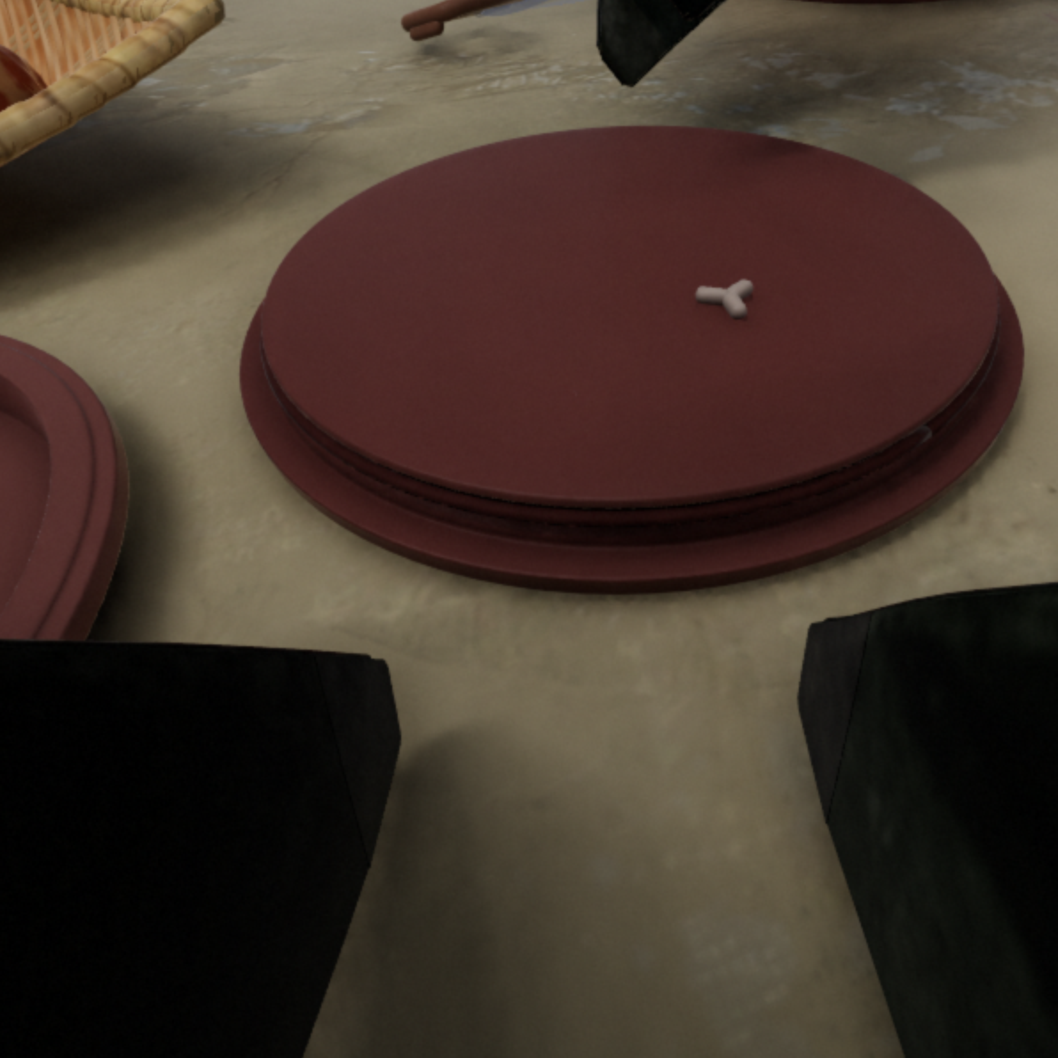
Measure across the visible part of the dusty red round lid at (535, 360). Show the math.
Actual size ≈ 13.0 cm
Endpoints: (239, 360), (1023, 360)
Apparent size = 1023 - 239 = 784 px
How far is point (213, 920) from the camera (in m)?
0.044
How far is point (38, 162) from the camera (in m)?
0.222
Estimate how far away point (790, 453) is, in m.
0.100
